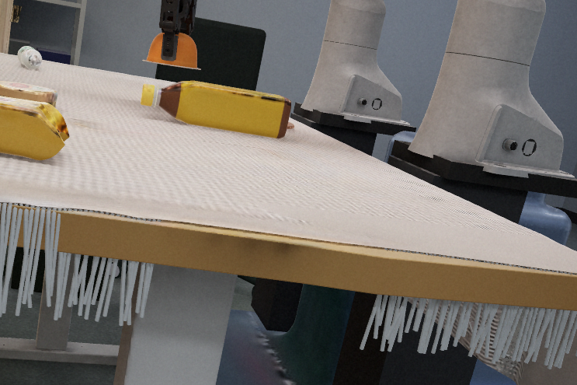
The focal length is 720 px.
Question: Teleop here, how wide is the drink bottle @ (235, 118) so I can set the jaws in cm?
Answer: about 6.3 cm

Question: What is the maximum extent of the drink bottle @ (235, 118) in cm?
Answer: about 18.9 cm

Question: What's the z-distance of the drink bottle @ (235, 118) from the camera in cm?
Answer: about 98.9 cm

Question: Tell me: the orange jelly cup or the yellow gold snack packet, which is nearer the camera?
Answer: the yellow gold snack packet

